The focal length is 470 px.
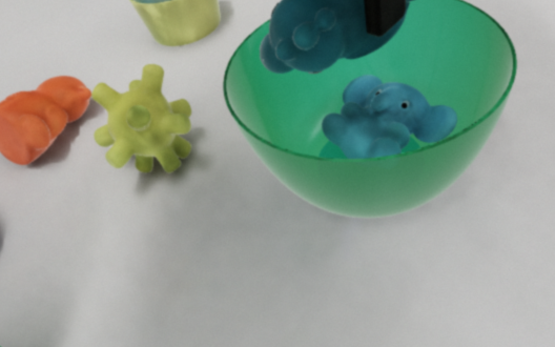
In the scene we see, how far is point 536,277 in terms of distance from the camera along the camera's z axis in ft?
0.778

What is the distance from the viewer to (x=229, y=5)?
499 mm

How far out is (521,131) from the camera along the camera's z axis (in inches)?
11.94

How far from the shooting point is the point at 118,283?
28.6 cm

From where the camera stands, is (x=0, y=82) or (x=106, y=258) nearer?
(x=106, y=258)

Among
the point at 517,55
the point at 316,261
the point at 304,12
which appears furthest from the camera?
the point at 517,55

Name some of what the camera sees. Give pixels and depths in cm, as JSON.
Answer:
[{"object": "rainbow stacking cups", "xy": [187, 21], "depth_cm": 44.1}, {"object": "orange animal toy", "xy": [11, 121], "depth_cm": 35.2}, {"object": "blue animal toy", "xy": [385, 115], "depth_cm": 28.9}, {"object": "yellow spiky toy", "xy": [144, 128], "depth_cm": 30.5}]

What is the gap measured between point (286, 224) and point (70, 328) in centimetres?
13.8

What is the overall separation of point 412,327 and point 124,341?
154 millimetres

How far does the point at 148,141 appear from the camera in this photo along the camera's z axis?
0.314 m

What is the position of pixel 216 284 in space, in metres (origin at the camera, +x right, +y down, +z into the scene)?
(-0.035, 0.064, 0.272)

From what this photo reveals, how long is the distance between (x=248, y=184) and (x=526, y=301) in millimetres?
177

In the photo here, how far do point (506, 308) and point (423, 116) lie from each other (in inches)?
4.78

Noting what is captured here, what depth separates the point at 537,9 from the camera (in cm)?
38.8

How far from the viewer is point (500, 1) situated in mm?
407

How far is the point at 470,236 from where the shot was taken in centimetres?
26.0

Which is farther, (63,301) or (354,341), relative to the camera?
(63,301)

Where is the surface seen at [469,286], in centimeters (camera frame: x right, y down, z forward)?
(9.9, 5.8, 24.1)
